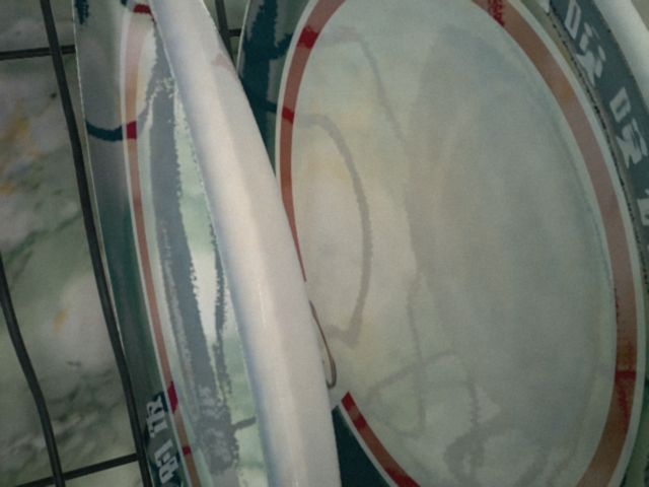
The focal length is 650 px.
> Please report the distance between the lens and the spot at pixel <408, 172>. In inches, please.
6.3 inches
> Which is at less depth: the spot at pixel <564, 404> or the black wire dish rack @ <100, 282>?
the spot at pixel <564, 404>
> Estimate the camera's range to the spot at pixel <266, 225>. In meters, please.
0.066 meters
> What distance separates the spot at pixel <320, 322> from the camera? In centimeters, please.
22.3 centimeters
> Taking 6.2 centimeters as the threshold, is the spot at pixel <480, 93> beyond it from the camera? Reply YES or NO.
YES
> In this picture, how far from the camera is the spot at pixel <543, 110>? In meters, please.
0.114 meters
